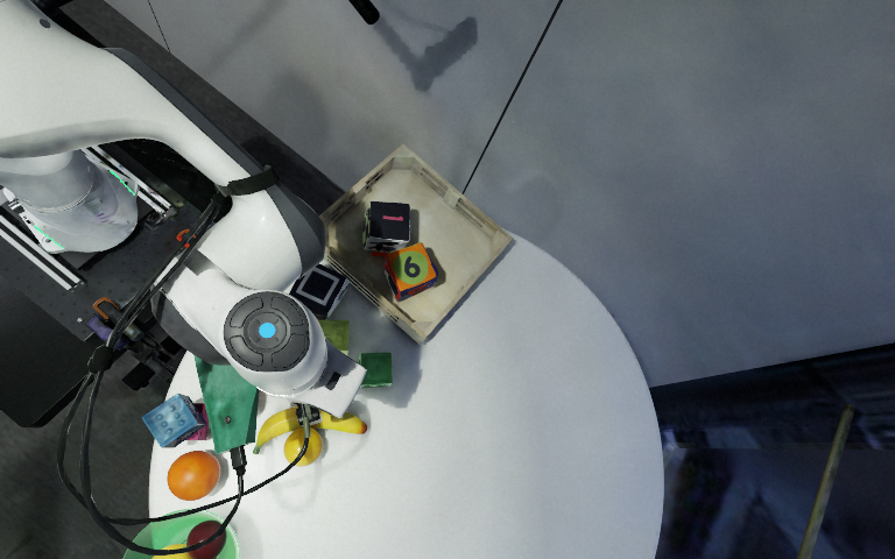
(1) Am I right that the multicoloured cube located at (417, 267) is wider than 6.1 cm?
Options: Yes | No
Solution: Yes
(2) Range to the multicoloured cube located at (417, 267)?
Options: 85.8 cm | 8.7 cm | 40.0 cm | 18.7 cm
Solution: 85.8 cm
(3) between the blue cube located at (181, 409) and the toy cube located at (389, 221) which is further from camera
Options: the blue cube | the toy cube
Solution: the toy cube
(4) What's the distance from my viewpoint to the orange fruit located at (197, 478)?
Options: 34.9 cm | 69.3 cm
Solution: 69.3 cm
